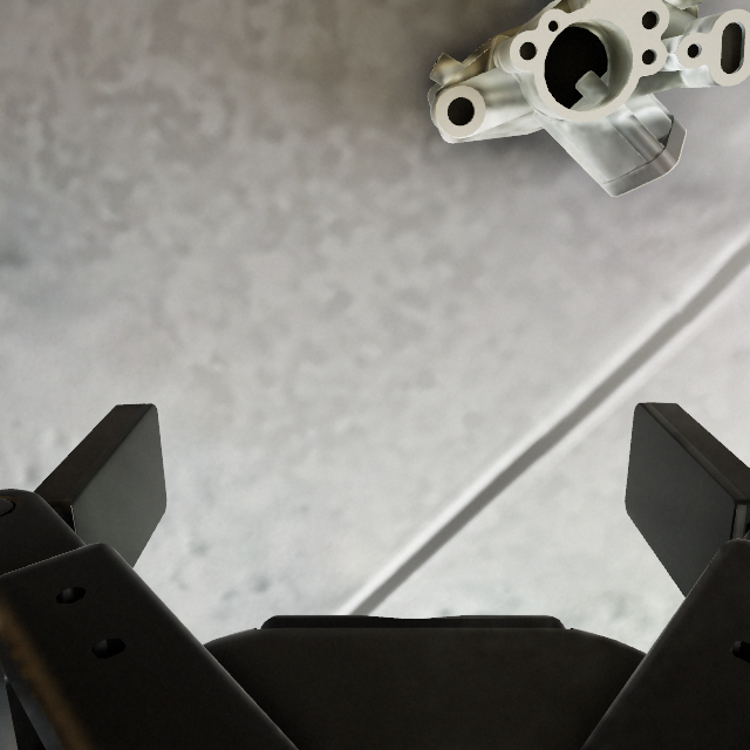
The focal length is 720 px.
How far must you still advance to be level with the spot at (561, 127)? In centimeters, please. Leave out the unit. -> 10.6
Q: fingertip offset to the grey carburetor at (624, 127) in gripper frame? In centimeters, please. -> 6.9 to the right, 5.7 up, 9.0 forward
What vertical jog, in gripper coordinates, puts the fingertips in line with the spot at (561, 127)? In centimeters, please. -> 5.7 up
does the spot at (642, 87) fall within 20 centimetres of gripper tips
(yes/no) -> yes
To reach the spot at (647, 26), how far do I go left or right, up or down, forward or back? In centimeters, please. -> 6.8 to the right, 8.2 up, 7.7 forward
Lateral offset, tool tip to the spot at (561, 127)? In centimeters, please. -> 5.5 to the right
